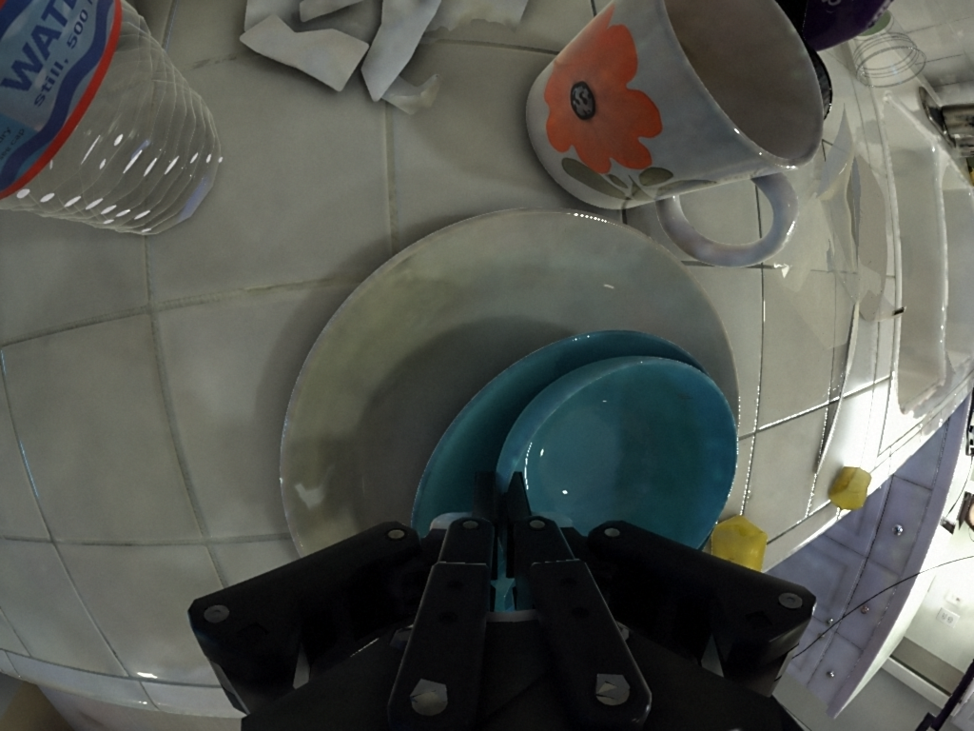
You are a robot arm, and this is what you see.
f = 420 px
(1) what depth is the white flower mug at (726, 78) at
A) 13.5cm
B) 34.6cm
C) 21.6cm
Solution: A
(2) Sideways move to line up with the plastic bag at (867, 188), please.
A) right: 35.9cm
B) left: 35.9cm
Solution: A
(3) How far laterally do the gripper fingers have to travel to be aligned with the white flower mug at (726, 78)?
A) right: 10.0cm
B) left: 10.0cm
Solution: A
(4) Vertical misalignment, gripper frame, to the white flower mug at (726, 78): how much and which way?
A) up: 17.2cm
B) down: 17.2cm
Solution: A
